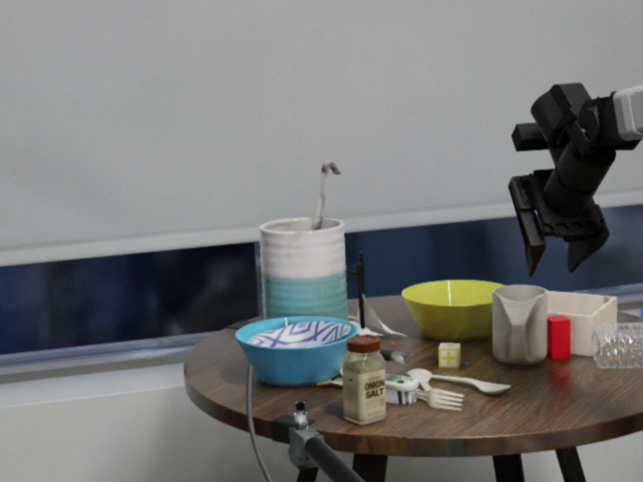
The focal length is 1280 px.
<question>Can you estimate how far the yellow bowl located at (468, 307) is from the blue bowl located at (284, 362) (feet)? Roughly is fine. Number only.</question>
<answer>1</answer>
<question>Can you estimate how far the spot at pixel (27, 363) is from the seasoning jar located at (371, 368) (feet)? Roughly is fine. Number only.</question>
<answer>4</answer>
<question>Can you estimate how far the spot at pixel (213, 390) is from the spot at pixel (468, 398) (feet)? Roughly is fine. Number only.</question>
<answer>1</answer>
<question>Can you estimate how far the bent metallic strip located at (326, 172) is from the spot at pixel (86, 452) (feet)? Roughly is fine. Number only.</question>
<answer>3</answer>
<question>Tell me how far into the scene the spot at pixel (213, 390) sits, measured from the camera. Answer in feet. Roughly is fine. Number only.</question>
<answer>6</answer>
<question>What's nearer the camera in this picture, the seasoning jar located at (371, 368) or the spot at pixel (582, 329)?</question>
<answer>seasoning jar located at (371, 368)</answer>
<question>Camera distance of the blue bowl located at (284, 362) (feet)? Roughly is fine. Number only.</question>
<answer>6</answer>
